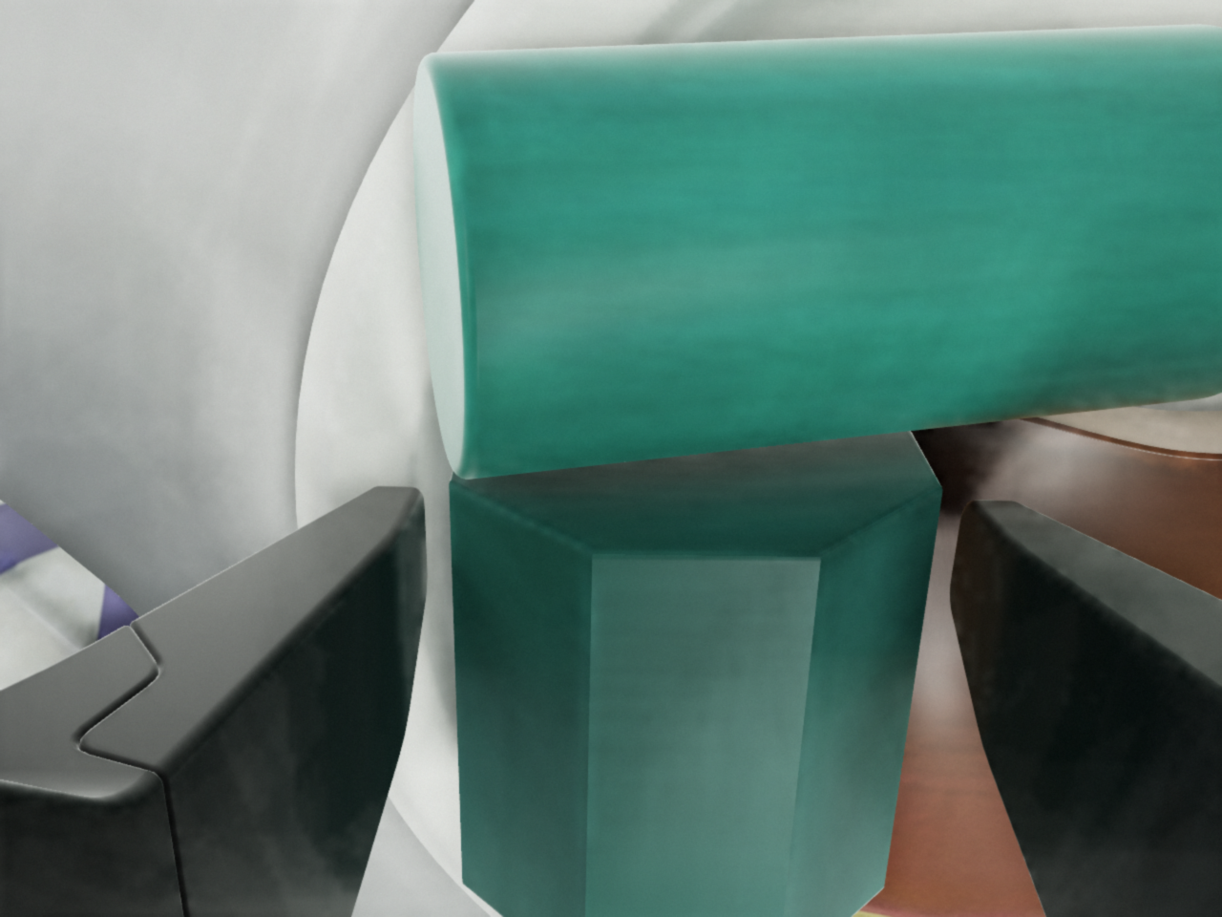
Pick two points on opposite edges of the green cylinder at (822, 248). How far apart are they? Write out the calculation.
True size ≈ 2.7 cm
Edge pixels: (815, 38), (830, 439)
Apparent size = sqrt((830 - 815)^2 + (439 - 38)^2) = 401 px
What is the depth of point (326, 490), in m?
0.112
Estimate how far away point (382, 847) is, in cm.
15.6
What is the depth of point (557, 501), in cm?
9.3
